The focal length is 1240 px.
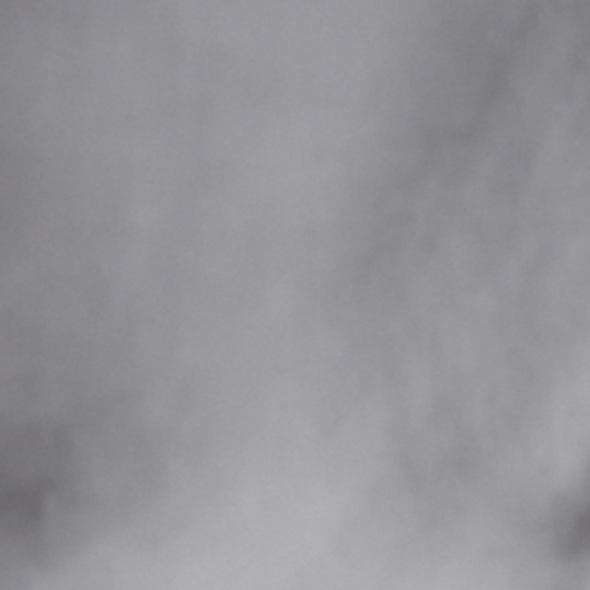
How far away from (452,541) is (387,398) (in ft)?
0.120

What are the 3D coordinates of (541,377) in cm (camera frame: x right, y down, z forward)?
(2.6, 0.9, 13.4)

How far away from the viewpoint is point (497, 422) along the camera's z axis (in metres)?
0.136

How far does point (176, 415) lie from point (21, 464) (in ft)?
0.047

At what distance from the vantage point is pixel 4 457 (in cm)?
10.0

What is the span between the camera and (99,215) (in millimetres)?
88

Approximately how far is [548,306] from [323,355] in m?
0.026

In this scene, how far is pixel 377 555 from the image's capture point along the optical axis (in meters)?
0.144

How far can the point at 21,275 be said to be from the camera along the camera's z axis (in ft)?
0.290

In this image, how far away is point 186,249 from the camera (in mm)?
95

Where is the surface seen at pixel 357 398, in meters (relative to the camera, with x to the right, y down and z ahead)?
(0.006, 0.010, 0.120)

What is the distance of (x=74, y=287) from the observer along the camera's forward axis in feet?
0.300

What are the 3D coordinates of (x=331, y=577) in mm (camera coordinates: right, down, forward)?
(4, 33, 142)

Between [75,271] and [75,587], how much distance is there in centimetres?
4.1

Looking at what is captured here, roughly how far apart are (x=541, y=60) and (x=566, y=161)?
0.043 feet

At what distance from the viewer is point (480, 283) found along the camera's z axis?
0.117m

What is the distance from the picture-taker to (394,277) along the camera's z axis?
0.360ft

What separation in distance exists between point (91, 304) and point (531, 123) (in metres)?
0.039
